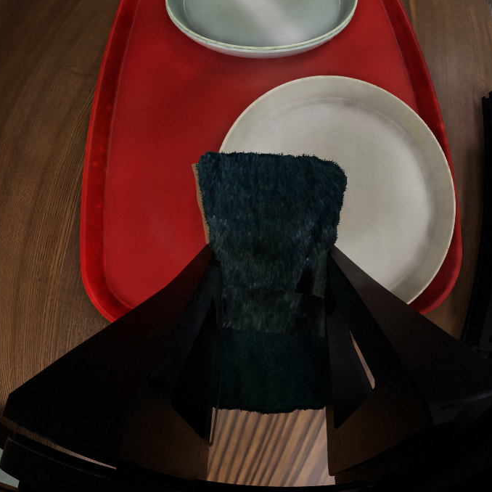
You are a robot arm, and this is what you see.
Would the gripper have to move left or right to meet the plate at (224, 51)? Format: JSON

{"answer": "left"}

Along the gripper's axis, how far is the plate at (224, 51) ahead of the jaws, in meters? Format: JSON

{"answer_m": 0.172}

